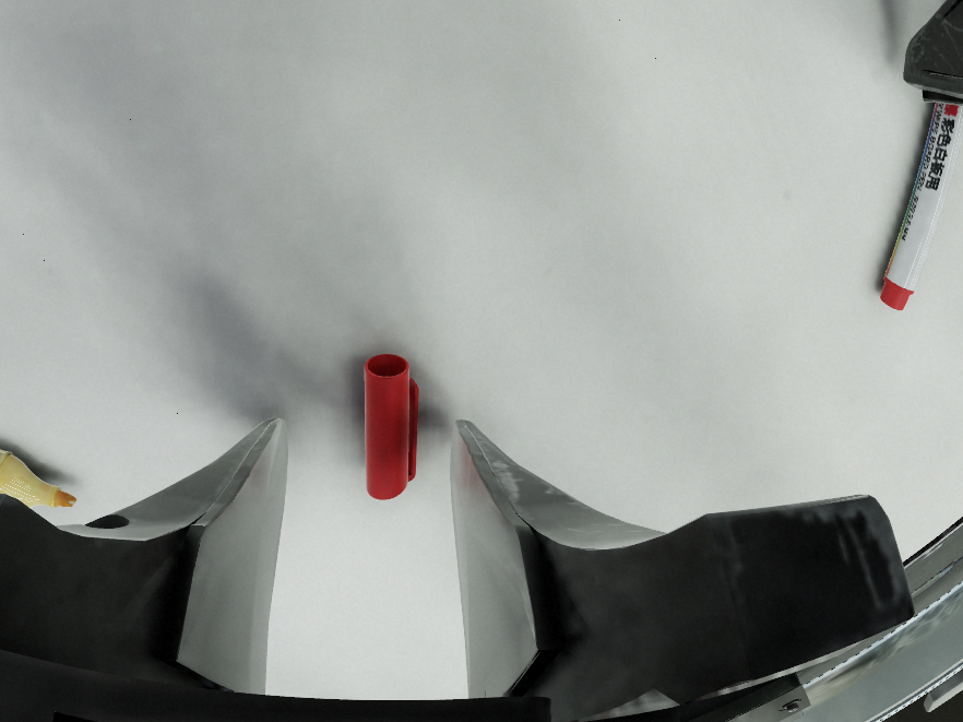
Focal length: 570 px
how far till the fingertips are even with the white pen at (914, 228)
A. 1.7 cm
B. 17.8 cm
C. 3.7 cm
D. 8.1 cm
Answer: A.
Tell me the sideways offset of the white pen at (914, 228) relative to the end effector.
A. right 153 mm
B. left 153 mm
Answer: A.
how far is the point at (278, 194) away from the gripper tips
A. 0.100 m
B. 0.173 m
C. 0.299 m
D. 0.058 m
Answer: D.
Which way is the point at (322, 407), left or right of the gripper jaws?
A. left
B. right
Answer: A.
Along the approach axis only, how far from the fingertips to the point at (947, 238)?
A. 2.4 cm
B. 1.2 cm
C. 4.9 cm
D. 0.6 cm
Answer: A.
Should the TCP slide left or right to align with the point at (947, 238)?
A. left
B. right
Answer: B.
